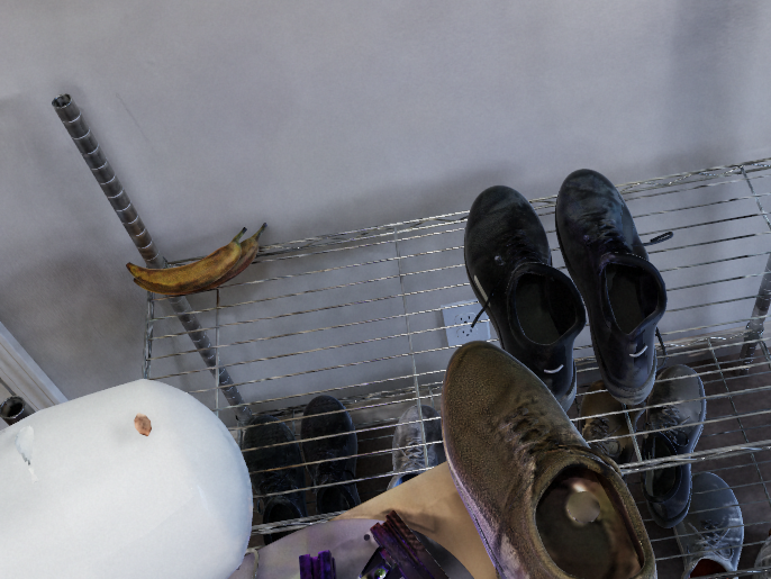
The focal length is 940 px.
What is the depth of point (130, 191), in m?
1.192
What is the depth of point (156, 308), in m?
1.383
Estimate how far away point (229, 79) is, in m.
1.080
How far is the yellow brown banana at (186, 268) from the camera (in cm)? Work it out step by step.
Actual span ~ 13.1 cm
Endpoints: (141, 282), (241, 252)
Span in the image = sqrt((241 - 141)**2 + (282 - 252)**2) = 104 px
Depth = focal length * actual span / span in the image = 940 * 13.1 / 104 = 118.4 cm
